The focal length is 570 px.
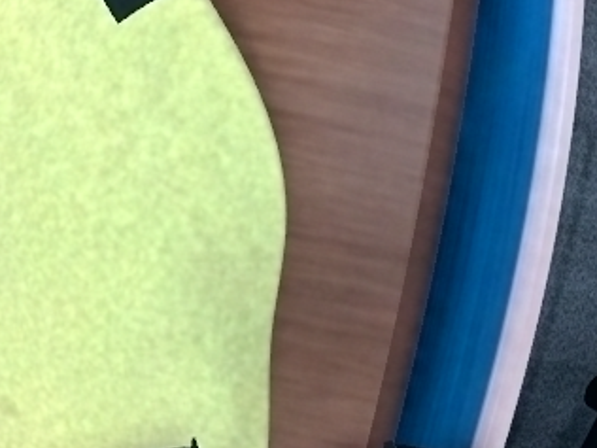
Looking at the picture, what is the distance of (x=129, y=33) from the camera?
94mm

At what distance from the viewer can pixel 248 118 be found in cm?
9.8

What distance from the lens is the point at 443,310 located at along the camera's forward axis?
10.8cm

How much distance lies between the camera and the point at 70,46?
9.7cm

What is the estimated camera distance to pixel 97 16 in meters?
0.095

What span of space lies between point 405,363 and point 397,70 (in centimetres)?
5.5

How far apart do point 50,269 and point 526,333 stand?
0.269ft

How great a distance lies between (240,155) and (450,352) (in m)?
0.051

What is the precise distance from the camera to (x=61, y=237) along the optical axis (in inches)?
3.84

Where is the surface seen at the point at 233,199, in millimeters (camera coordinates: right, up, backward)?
(-11, 4, -99)

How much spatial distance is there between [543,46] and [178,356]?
8.2cm

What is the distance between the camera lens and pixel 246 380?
0.100 metres

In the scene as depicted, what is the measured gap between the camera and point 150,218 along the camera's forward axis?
98 millimetres

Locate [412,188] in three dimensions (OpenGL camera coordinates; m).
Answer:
(0.021, 0.007, -0.102)

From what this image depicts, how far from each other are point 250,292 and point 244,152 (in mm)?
25

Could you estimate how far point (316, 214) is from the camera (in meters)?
0.102

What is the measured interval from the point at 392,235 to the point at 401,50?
0.113ft

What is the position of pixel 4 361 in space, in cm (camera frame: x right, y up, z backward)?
(-5.7, -2.6, -9.8)
